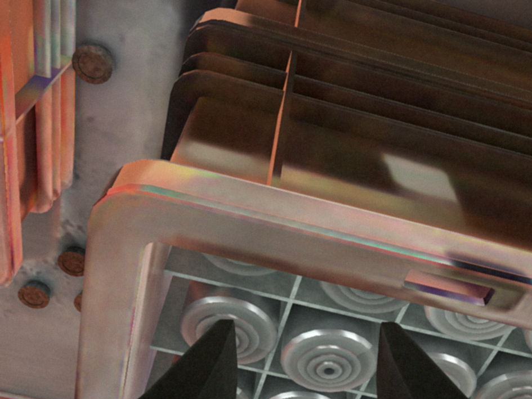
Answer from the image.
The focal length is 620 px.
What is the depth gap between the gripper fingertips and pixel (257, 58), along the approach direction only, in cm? The gripper's remaining advance to be level with pixel (257, 58) is 14.9 centimeters.
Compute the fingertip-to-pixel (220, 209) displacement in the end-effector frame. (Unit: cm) Relative to the jaws and in their own frame, pixel (220, 209) is 2.0 centimeters to the left, 0.8 centimeters up and 3.7 centimeters forward.
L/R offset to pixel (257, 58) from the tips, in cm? The sideways correction needed to align the end effector with pixel (257, 58) is 2.1 centimeters to the left.
